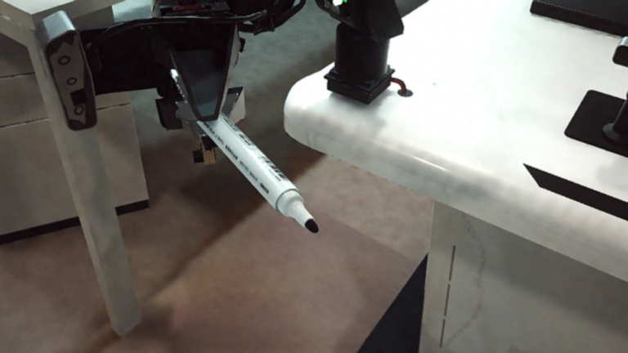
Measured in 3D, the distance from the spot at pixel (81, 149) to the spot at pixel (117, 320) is 43.8cm.
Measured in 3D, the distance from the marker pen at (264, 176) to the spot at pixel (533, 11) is 73.5cm.
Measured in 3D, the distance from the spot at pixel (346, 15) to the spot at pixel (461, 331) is 56.8cm.
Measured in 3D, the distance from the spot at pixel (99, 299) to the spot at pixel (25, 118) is 44.4cm.
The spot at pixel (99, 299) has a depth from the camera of 130.2cm.
